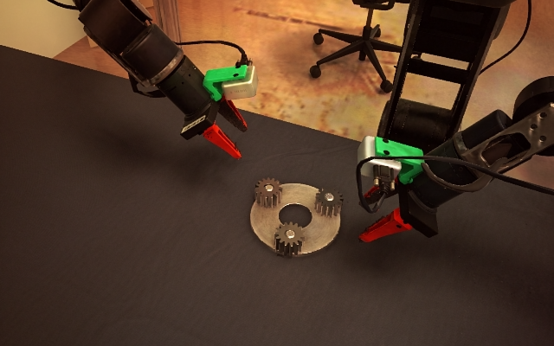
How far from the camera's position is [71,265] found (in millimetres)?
606

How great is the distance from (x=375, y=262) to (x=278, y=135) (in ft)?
1.007

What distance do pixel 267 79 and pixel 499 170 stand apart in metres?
2.213

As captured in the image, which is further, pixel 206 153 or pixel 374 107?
pixel 374 107

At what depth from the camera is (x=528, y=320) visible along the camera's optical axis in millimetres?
563

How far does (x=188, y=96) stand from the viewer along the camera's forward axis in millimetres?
568

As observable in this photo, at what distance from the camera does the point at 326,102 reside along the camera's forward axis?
2401 mm

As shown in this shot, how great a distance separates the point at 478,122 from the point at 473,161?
0.149ft

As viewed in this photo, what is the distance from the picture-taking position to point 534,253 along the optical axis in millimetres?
636

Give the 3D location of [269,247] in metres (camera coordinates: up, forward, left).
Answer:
(-0.108, 0.628, 0.011)

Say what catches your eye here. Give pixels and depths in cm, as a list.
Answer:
- swivel chair (373, 4): 230.0 cm
- silver carrier (323, 228): 65.0 cm

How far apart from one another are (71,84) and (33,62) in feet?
0.450

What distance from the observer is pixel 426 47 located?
0.936m

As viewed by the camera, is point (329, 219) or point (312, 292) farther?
point (329, 219)

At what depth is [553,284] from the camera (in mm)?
602

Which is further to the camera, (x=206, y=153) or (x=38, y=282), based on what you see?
(x=206, y=153)

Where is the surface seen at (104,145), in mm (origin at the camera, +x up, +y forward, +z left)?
(49, 781, 308)

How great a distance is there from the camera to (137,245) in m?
0.632
